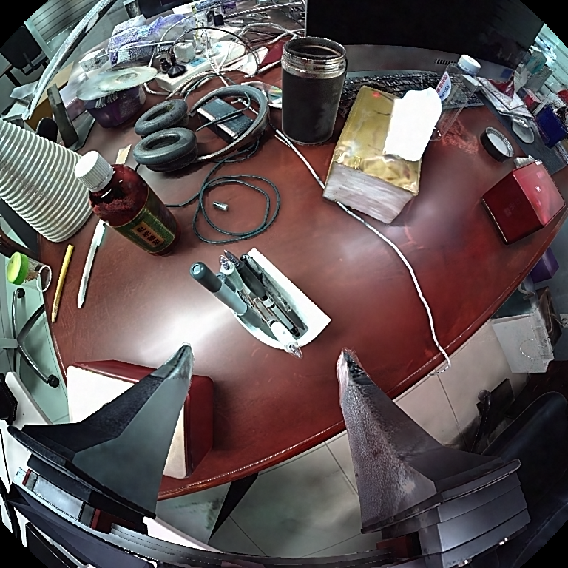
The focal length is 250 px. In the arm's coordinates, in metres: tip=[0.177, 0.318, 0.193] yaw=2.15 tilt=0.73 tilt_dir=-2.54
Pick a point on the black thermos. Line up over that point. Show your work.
Black thermos: pixel (302, 61)
Going straight down, the gripper lands at: (277, 345)
Gap right in the picture ≈ 0.018 m
Gap up in the picture ≈ 0.293 m
Picture right, in the arm's axes = (cos(yaw), sin(yaw)) = (cos(2.15), sin(2.15)) = (-0.547, 0.837)
Picture up, in the arm's axes = (-sin(yaw), cos(yaw)) = (-0.837, -0.547)
Move = gap right × picture right + gap up × picture up = 0.018 × (-0.547, 0.837) + 0.293 × (-0.837, -0.547) = (-0.255, -0.145) m
New position = tip + move = (0.177, 0.318) + (-0.255, -0.145) = (-0.078, 0.173) m
Distance to move = √((-0.255)² + (-0.145)²) = 0.293 m
Already lined up (within 0.02 m)? 0.293 ≥ 0.02, so no
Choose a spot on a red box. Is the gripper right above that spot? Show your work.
Red box: pixel (531, 207)
Going straight down, the gripper lands at: (277, 345)
Gap right in the picture ≈ 0.359 m
Gap up in the picture ≈ 0.178 m
Picture right, in the arm's axes = (cos(yaw), sin(yaw)) = (cos(2.15), sin(2.15)) = (-0.547, 0.837)
Picture up, in the arm's axes = (-sin(yaw), cos(yaw)) = (-0.837, -0.547)
Move = gap right × picture right + gap up × picture up = 0.359 × (-0.547, 0.837) + 0.178 × (-0.837, -0.547) = (-0.345, 0.203) m
New position = tip + move = (0.177, 0.318) + (-0.345, 0.203) = (-0.168, 0.521) m
Distance to move = √((-0.345)² + 0.203²) = 0.400 m
Lined up (within 0.02 m)? 0.400 ≥ 0.02, so no
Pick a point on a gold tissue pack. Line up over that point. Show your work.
Gold tissue pack: pixel (370, 115)
Going straight down, the gripper lands at: (277, 345)
Gap right in the picture ≈ 0.105 m
Gap up in the picture ≈ 0.270 m
Picture right, in the arm's axes = (cos(yaw), sin(yaw)) = (cos(2.15), sin(2.15)) = (-0.547, 0.837)
Picture up, in the arm's axes = (-sin(yaw), cos(yaw)) = (-0.837, -0.547)
Move = gap right × picture right + gap up × picture up = 0.105 × (-0.547, 0.837) + 0.270 × (-0.837, -0.547) = (-0.283, -0.060) m
New position = tip + move = (0.177, 0.318) + (-0.283, -0.060) = (-0.106, 0.258) m
Distance to move = √((-0.283)² + (-0.060)²) = 0.289 m
Already lined up (within 0.02 m)? 0.289 ≥ 0.02, so no
